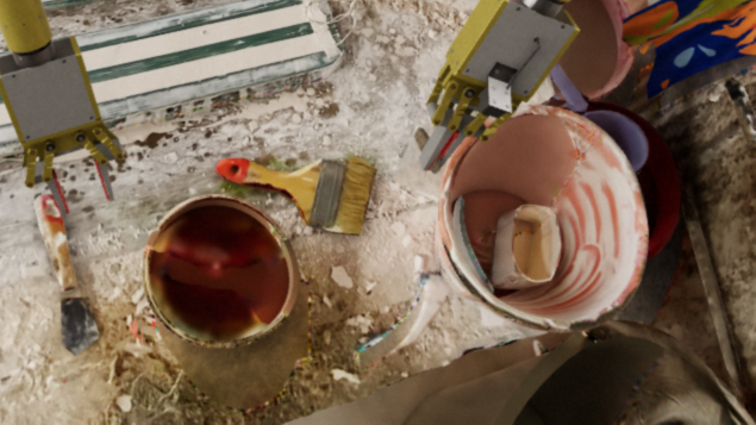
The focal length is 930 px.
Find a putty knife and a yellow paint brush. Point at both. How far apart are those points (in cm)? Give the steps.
Putty knife: pixel (56, 229), depth ≈ 114.4 cm
Yellow paint brush: pixel (342, 205), depth ≈ 122.9 cm
Offset across the image ≈ 35.6 cm
Depth offset = 122.9 - 114.4 = 8.5 cm
Total distance = √(offset across the image² + depth offset²) = √(35.6² + 8.5²) = 36.6 cm
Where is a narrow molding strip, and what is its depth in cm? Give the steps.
Position in the image: (138, 64)
Edge pixels: (201, 7), (222, 104)
Span in the image = √((222 - 201)² + (104 - 7)²) = 99 px
True span ≈ 14.0 cm
Distance from the camera = focal length × true span / span in the image = 930 × 14.0 / 99 = 131.5 cm
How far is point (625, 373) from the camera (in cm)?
165.9
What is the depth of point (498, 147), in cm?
119.1
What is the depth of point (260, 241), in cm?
119.4
